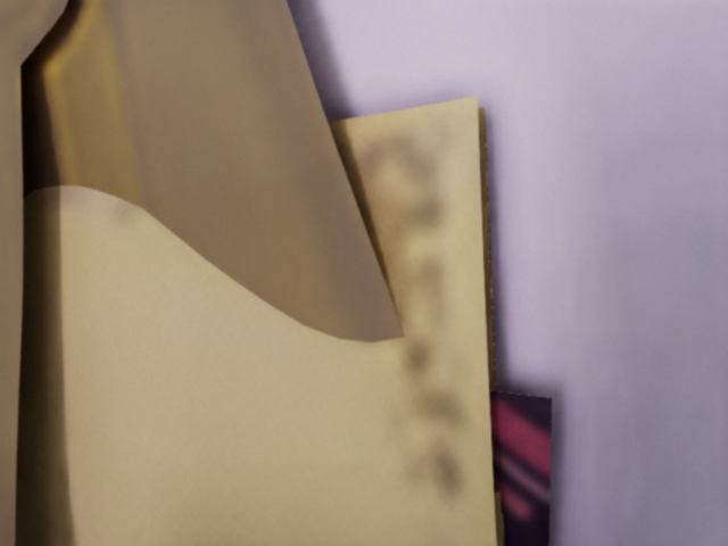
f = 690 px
### I need the actual distance from the surface at 509,362 to the surface at 443,468, not the on-screen one. Answer in a sentence.
The distance of the surface at 509,362 from the surface at 443,468 is about 1.7 cm.

### How far off is the surface at 579,352 from whoever took this picture? Answer in a sentence.
The surface at 579,352 is at a depth of 8.7 cm.

### Are the camera and the surface at 3,451 less than 20 cm apart?
Yes.

### How far would I have to move to get from the surface at 579,352 to the surface at 185,304 in a straight line? Reply in plain English.
Straight-line distance, the surface at 579,352 to the surface at 185,304: 5.3 cm.

### Give me the depth of the surface at 185,304. Answer in a sentence.
The camera is separated from the surface at 185,304 by 9.5 cm.

### I'm checking: the surface at 267,172 further than 4 cm from the camera?
Yes.

